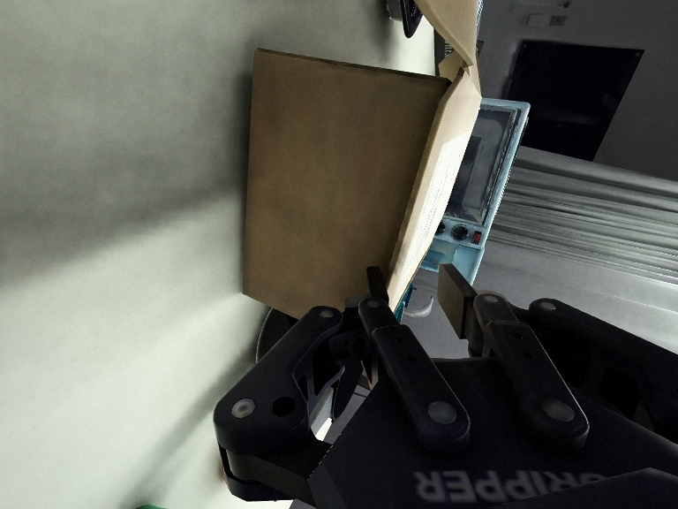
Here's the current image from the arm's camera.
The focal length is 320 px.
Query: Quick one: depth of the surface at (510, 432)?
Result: 7.4 centimeters.
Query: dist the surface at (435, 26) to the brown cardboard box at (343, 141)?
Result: 8.7 centimeters.
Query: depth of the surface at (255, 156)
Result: 19.5 centimeters.
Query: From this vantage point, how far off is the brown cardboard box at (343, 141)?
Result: 16.9 centimeters.
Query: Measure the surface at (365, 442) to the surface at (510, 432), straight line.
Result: 3.3 centimeters.
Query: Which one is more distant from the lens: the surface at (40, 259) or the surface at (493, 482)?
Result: The surface at (40, 259).
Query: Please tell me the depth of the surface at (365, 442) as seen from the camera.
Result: 7.3 centimeters.
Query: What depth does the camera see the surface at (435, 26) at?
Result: 8.5 centimeters.
